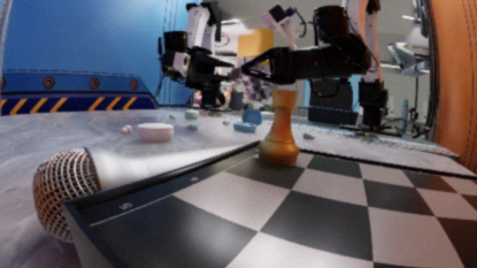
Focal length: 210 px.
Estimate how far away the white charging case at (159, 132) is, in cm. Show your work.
Actual size ≈ 5.7 cm
Endpoints: (137, 132), (173, 132)
Size in pixels = 173 - 137 = 36 px
Depth = focal length · actual size / size in pixels = 210 · 5.7 / 36 = 33.2 cm
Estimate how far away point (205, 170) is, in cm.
10.3
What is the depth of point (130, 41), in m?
0.864
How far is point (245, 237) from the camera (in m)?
0.051
